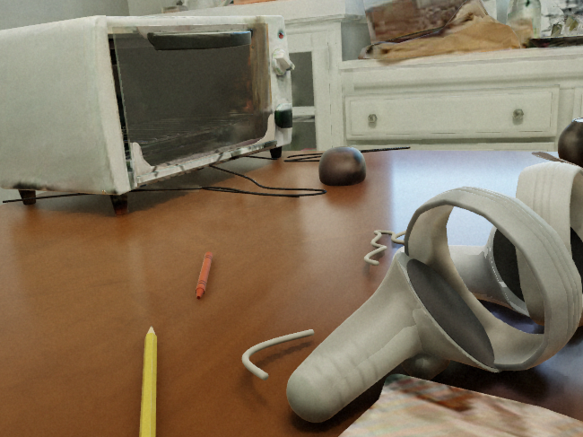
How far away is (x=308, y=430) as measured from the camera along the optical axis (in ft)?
0.854

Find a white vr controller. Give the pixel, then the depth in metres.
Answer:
(384, 330), 0.269 metres

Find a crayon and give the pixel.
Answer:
(200, 287)

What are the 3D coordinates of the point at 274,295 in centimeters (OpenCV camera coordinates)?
(-1.2, 5.4, 40.5)

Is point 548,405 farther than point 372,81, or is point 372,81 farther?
point 372,81

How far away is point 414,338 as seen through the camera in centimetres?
27.4

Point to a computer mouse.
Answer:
(341,170)

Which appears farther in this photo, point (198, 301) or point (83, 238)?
point (83, 238)

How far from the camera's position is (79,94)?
604mm

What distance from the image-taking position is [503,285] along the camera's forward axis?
0.343 meters

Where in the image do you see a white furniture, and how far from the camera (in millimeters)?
(390, 122), 1899 millimeters

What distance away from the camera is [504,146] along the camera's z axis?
183.2cm

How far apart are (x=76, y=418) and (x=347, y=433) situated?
0.444 feet

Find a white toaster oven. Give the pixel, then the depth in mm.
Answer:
(55, 100), 625 mm

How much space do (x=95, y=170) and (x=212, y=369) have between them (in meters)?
0.376

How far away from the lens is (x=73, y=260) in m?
0.511

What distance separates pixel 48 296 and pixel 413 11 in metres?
1.793

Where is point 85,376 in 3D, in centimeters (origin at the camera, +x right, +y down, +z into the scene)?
(-11.5, 8.8, 32.0)

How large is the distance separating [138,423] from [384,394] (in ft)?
0.384

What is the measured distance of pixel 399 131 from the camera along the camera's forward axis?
74.69 inches

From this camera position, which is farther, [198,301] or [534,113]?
[534,113]

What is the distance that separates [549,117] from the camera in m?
1.734
